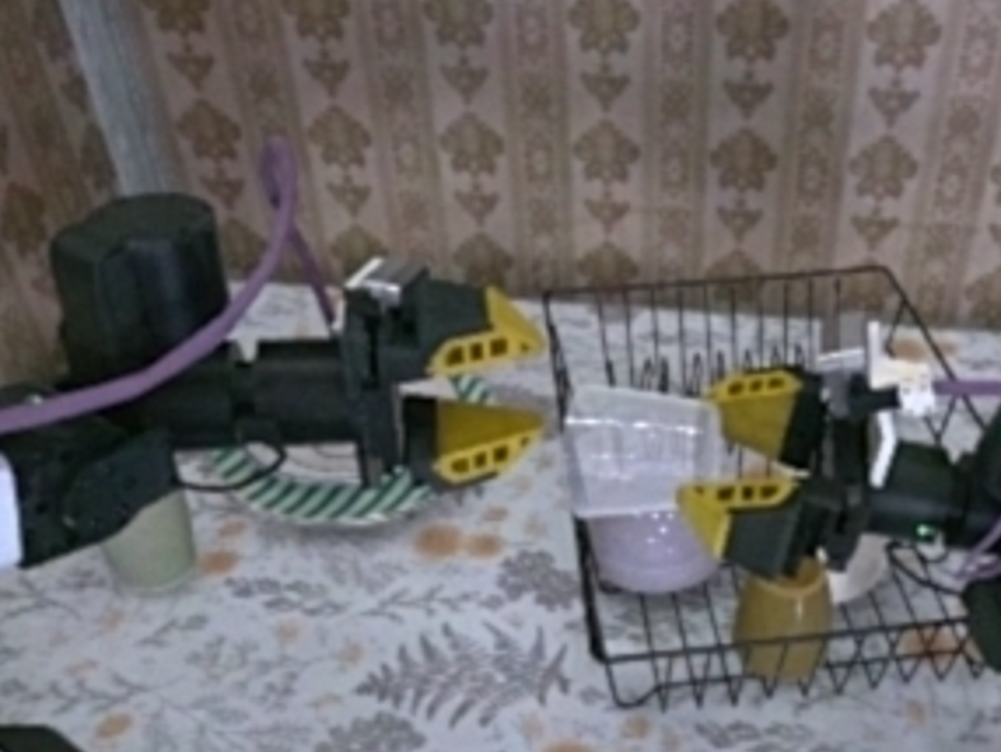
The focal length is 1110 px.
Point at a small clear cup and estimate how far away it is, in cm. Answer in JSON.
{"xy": [666, 431], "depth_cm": 59.4}
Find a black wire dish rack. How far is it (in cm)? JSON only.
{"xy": [617, 659], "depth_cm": 68.2}
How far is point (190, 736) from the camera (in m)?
0.778
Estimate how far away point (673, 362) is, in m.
1.133
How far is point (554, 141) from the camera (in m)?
1.141
